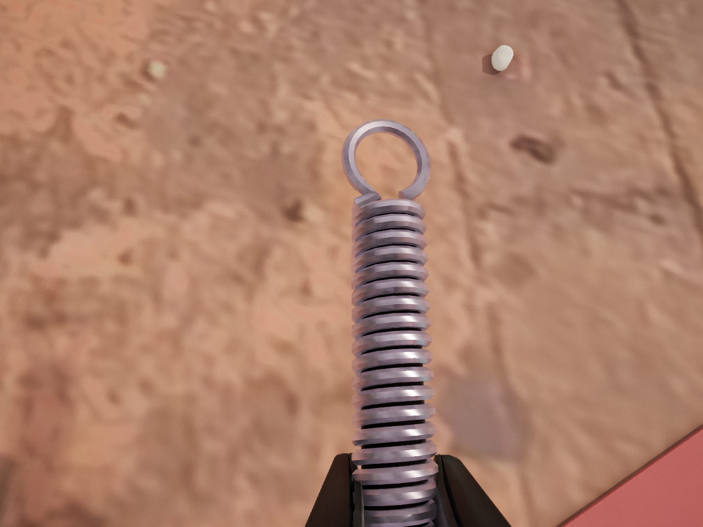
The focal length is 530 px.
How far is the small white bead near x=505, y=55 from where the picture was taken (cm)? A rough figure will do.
23 centimetres
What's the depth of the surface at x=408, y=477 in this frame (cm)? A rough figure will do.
7 centimetres
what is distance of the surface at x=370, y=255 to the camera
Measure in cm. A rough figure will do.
9 centimetres
